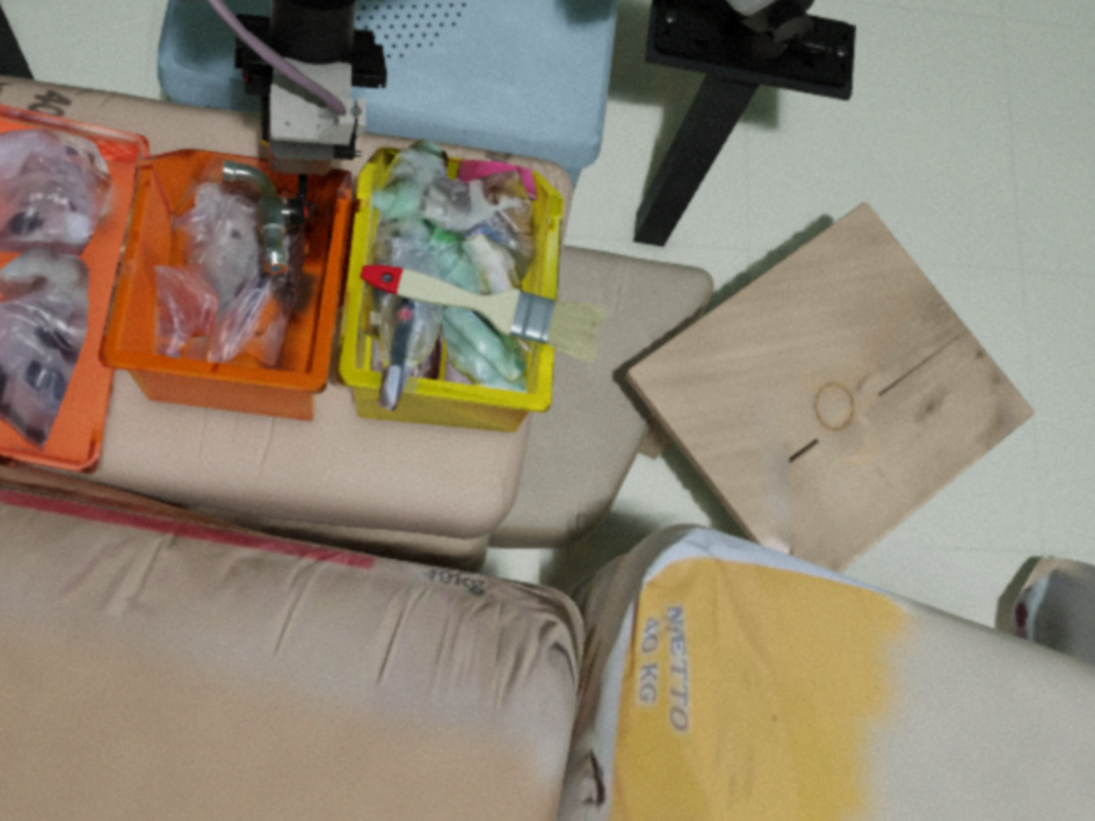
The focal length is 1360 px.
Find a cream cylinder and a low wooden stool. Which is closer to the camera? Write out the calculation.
Cream cylinder: pixel (480, 257), depth ~ 108.2 cm
Low wooden stool: pixel (728, 414), depth ~ 146.5 cm
Depths: 108.2 < 146.5
Answer: cream cylinder
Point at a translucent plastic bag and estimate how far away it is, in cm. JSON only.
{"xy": [190, 310], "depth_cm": 106.6}
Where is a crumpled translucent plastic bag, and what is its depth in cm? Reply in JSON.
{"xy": [43, 329], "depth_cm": 106.3}
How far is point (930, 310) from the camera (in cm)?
154.3
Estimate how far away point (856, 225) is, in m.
1.55
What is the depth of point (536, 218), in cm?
118.7
